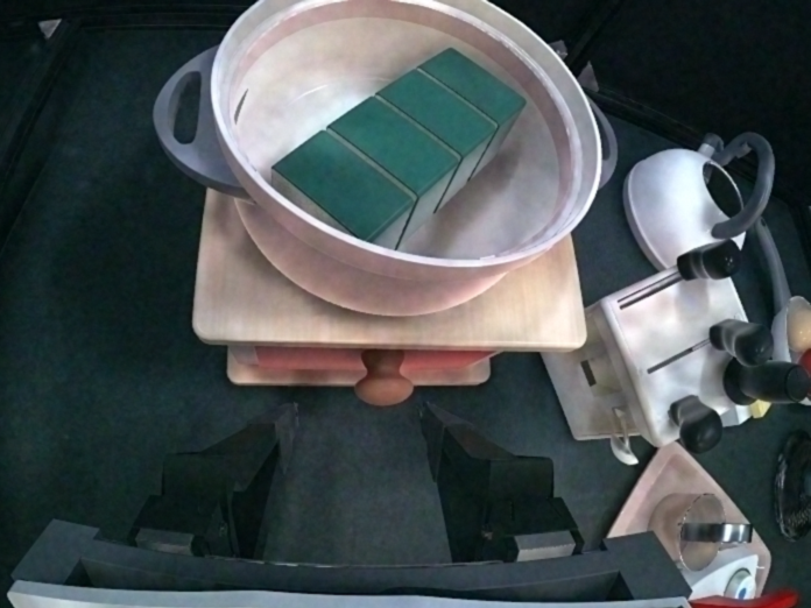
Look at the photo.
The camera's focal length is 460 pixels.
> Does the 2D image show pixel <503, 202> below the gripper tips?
no
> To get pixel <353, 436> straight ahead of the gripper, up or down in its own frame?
down
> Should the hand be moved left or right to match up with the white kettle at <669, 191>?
right
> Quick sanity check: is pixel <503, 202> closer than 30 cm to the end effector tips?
yes
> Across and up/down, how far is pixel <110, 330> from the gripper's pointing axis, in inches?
5.7 in to the left and 0.6 in up
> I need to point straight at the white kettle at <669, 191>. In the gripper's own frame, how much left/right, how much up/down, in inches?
9.3 in to the right and 4.0 in up
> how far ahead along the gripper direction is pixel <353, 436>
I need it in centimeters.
about 5.9 cm
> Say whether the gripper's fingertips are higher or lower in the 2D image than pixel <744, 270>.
lower
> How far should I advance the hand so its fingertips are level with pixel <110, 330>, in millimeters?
about 67 mm
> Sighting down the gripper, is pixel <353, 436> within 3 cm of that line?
no
